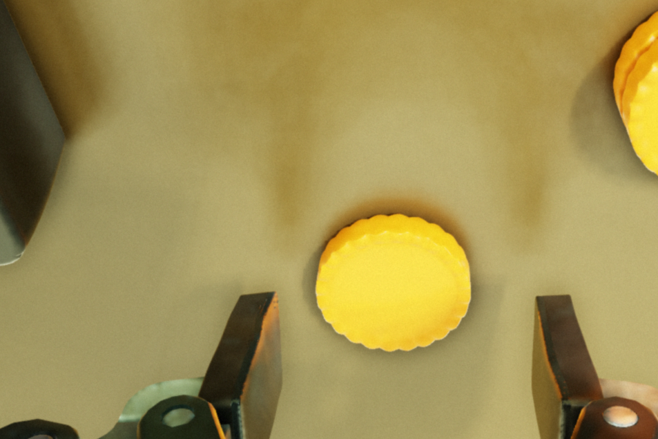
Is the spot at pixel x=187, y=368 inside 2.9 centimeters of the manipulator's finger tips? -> No
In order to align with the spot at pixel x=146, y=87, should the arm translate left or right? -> Left
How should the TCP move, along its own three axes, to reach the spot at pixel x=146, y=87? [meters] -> Left: 0.05 meters / up: 0.05 meters / forward: 0.01 meters
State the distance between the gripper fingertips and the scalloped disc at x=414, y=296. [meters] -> Around 0.01 meters
